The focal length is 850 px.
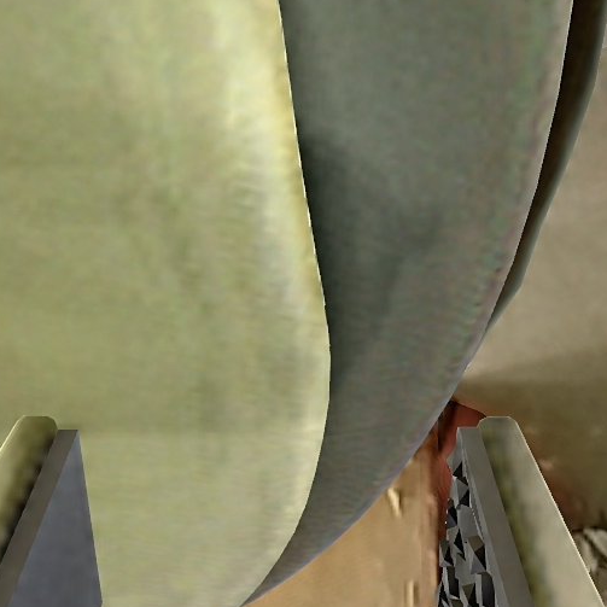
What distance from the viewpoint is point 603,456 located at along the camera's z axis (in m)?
1.365

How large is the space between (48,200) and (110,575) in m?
0.094

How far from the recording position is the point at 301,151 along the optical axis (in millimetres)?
98

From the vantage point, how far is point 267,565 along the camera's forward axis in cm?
16.2

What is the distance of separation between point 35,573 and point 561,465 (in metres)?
1.411

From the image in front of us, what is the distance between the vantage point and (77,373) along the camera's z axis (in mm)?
119

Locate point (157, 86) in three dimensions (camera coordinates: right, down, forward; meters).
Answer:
(-0.015, -0.022, 0.086)

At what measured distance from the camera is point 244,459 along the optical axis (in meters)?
0.134

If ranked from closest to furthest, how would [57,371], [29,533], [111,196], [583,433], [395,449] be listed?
[29,533] → [111,196] → [57,371] → [395,449] → [583,433]

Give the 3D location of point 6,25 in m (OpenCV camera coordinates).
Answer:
(-0.029, -0.027, 0.081)

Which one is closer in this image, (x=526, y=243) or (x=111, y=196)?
(x=111, y=196)

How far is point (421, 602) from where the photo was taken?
3.480ft

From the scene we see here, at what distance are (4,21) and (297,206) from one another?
0.119ft

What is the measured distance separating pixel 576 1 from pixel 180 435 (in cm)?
8.3

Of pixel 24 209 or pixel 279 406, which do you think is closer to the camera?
pixel 24 209

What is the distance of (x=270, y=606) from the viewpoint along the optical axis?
119.7cm

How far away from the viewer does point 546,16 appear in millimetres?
88

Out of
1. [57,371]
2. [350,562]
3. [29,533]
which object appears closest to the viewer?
[29,533]

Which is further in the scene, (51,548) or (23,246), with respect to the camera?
(23,246)

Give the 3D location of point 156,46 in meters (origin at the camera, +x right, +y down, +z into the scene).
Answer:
(-0.014, -0.025, 0.083)

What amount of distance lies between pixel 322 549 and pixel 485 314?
0.071m

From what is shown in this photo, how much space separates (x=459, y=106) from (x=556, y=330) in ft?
3.752

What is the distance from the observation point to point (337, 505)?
15.5 centimetres
